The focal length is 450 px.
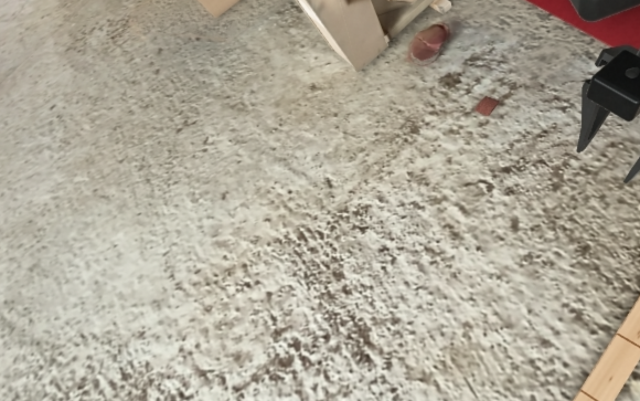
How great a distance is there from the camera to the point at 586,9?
63.7 cm

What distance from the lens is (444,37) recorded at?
830 mm

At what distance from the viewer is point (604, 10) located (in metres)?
0.63

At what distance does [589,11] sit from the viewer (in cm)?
63.6
